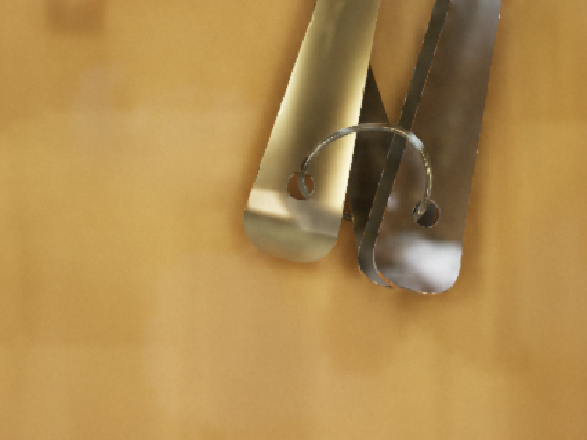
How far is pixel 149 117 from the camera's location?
0.704 feet

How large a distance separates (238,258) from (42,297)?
0.157 feet

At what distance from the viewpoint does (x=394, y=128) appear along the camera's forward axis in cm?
20.0

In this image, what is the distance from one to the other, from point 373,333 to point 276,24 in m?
0.08

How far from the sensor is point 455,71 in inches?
8.23

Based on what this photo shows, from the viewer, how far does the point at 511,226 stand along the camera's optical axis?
216mm

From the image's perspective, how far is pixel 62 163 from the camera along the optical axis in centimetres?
21.4

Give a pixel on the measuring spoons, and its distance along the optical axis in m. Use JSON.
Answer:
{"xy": [310, 128], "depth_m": 0.204}

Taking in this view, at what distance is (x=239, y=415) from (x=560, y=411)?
0.242 feet

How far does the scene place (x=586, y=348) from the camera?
0.707 ft

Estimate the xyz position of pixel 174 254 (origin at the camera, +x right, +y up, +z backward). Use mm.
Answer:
(-28, -8, -214)

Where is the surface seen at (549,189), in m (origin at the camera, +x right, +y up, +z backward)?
(0.059, 0.007, -0.216)

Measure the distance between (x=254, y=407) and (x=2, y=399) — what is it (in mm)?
60

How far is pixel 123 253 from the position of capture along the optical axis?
214 mm

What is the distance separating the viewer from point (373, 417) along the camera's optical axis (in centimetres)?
21.4
